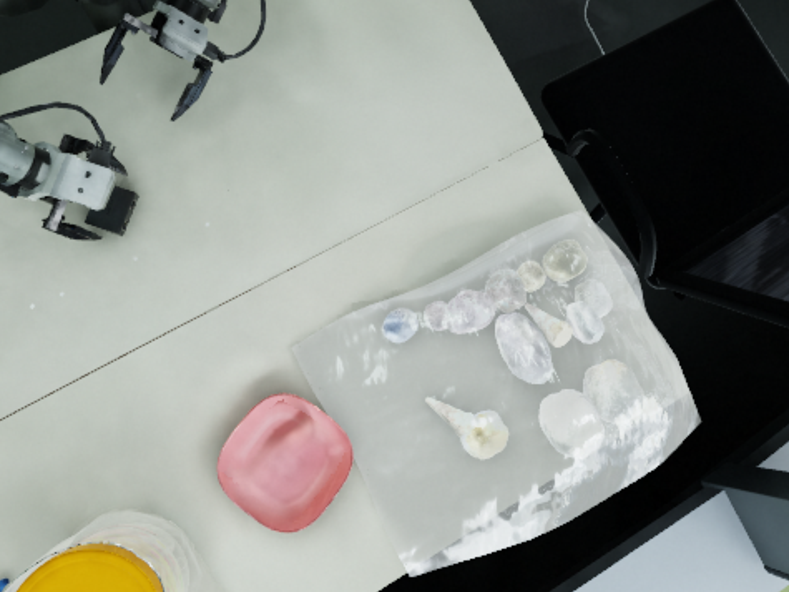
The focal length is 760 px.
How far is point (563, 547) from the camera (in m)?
1.688
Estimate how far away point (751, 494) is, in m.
1.251
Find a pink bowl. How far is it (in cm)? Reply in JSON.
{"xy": [274, 474], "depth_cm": 91.9}
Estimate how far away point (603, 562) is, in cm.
131.8
